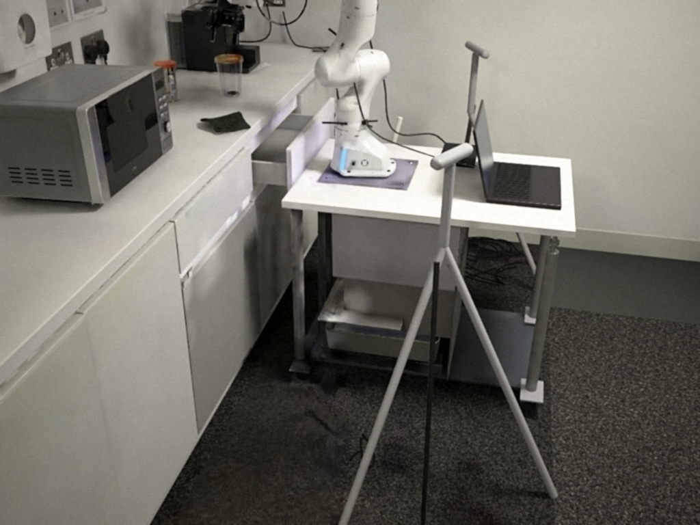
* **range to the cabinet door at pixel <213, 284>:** 224 centimetres
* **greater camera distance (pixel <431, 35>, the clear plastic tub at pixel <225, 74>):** Pixel <431, 35>
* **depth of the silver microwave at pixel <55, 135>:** 175 centimetres
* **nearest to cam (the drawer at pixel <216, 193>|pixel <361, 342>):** The drawer at pixel <216, 193>
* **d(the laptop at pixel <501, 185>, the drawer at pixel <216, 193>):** 91 centimetres
